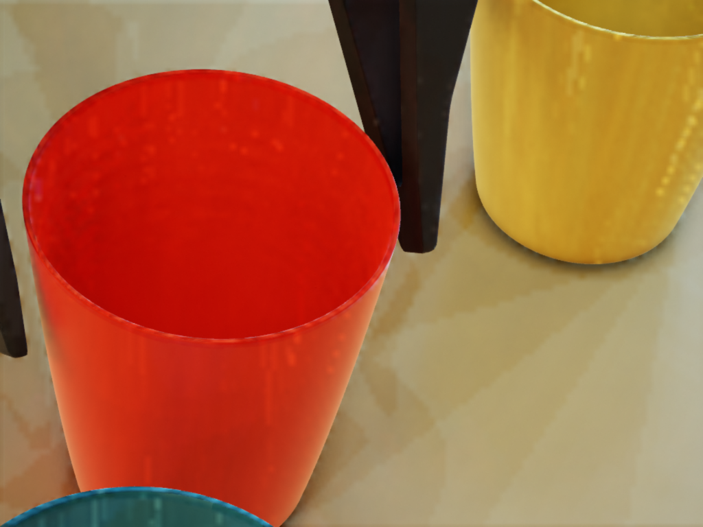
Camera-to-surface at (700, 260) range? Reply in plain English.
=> Measured from the camera, the surface at (700, 260) is 66.7 cm away.
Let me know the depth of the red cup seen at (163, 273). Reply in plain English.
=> Seen from the camera, the red cup seen at (163, 273) lies at a depth of 60.3 cm.
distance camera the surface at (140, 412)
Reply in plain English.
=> From the lens, the surface at (140, 412) is about 54.2 cm away.
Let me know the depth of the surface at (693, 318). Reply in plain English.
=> The distance between the camera and the surface at (693, 318) comes out to 65.3 cm.
